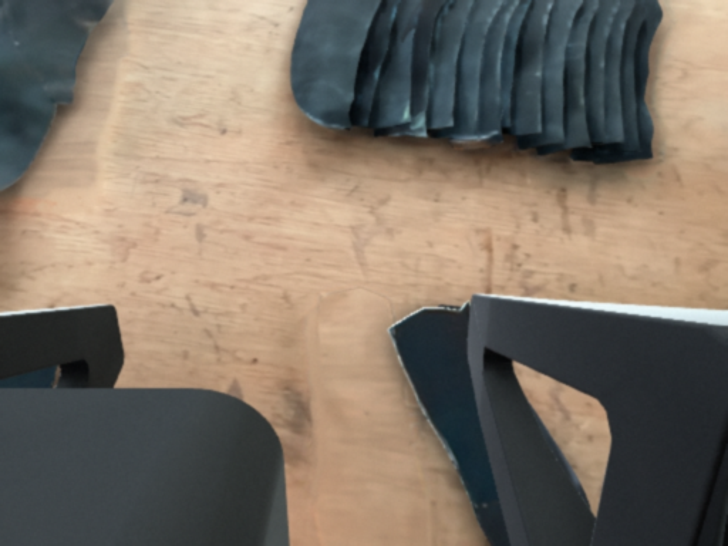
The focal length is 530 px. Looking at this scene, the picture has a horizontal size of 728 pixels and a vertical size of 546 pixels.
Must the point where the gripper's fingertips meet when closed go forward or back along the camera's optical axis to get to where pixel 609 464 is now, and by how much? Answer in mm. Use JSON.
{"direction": "back", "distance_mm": 62}

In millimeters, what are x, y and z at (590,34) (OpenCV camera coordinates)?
(135, -141, 315)

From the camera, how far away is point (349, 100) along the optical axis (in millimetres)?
295

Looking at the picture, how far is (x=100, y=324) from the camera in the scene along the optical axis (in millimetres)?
109

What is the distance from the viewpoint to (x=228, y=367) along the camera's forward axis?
0.257 metres

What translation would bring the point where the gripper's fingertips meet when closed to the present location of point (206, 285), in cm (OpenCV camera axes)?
(-6.5, -0.6, 15.5)

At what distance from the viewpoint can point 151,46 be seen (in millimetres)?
329

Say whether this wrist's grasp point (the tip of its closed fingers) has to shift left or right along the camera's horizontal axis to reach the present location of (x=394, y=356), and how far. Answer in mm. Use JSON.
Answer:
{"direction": "right", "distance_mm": 31}

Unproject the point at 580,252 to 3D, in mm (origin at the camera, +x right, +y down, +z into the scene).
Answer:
(115, -11, 280)

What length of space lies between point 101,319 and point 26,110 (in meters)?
0.252

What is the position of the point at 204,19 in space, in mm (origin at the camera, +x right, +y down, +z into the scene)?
(-102, -161, 337)

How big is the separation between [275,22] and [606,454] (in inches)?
12.17

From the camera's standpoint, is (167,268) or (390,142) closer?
(167,268)

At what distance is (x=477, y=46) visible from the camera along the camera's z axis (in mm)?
313

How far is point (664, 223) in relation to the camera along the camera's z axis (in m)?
0.287

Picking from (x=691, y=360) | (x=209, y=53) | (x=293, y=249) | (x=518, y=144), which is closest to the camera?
(x=691, y=360)

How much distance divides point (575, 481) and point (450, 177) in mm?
165

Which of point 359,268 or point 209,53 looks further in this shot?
point 209,53

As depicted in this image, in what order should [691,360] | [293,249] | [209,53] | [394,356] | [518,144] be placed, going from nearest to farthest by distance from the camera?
[691,360], [394,356], [293,249], [518,144], [209,53]

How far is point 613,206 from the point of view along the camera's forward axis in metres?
0.290

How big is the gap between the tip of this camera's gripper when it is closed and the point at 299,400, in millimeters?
144

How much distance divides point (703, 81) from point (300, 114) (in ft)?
0.801

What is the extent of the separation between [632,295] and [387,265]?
12.6cm

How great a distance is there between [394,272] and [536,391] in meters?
0.091

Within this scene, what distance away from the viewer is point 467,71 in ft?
1.014

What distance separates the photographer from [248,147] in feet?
0.993

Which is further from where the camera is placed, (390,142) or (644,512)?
(390,142)
